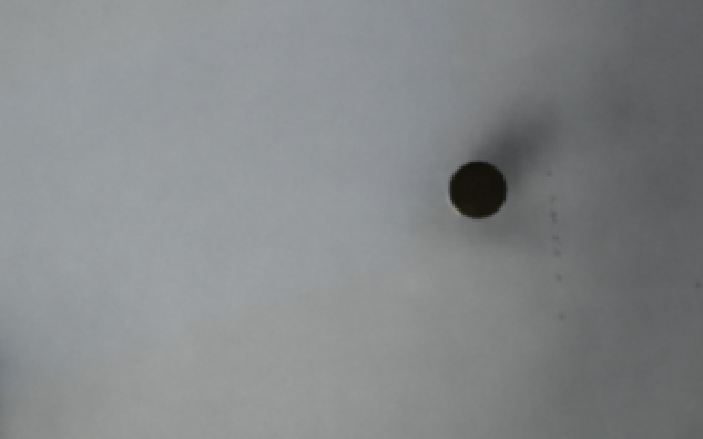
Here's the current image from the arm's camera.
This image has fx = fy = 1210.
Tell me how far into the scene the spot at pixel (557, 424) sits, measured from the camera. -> By my estimate, the spot at pixel (557, 424) is 17.6 cm from the camera.
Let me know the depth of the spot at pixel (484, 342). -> From the lens, the spot at pixel (484, 342) is about 17.7 cm away.
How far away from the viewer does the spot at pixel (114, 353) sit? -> The depth at the spot at pixel (114, 353) is 17.9 cm.
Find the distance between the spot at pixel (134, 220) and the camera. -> Measured from the camera, the spot at pixel (134, 220) is 17.9 cm away.
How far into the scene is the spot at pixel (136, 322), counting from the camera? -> The photo places the spot at pixel (136, 322) at a depth of 17.9 cm.
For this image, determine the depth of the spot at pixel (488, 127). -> Relative to the camera, the spot at pixel (488, 127) sits at a depth of 17.6 cm.
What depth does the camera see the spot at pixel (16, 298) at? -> Seen from the camera, the spot at pixel (16, 298) lies at a depth of 18.0 cm.
